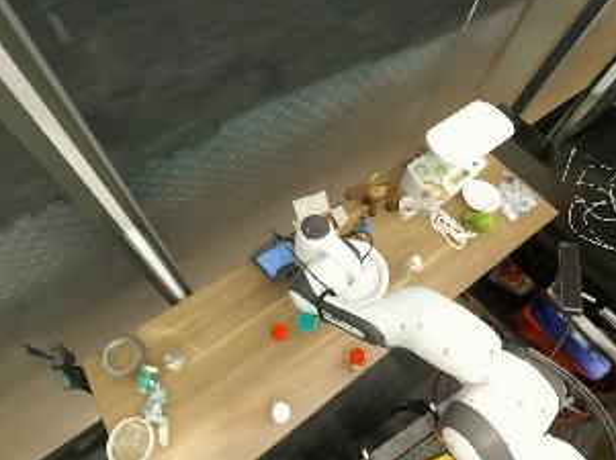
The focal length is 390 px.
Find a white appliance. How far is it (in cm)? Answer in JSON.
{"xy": [463, 158], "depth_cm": 106.8}
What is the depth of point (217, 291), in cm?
116.4
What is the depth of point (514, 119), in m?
1.69
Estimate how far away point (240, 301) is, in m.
1.15
